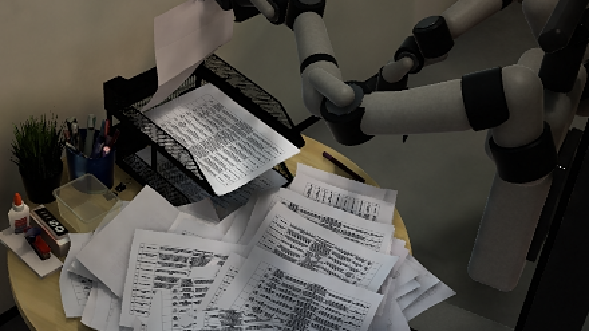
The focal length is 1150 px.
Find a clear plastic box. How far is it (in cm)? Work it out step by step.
Position in the image: (83, 205)
Endpoints: (67, 221), (103, 184)
Apparent size = √((103 - 67)² + (221 - 184)²) = 52 px
True size ≈ 10.1 cm
Distance = focal length × true size / apparent size = 1150 × 10.1 / 52 = 223.4 cm
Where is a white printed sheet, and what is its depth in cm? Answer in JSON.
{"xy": [181, 42], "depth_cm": 218.6}
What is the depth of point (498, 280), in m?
2.06
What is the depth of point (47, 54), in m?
2.30
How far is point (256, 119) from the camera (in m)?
2.35
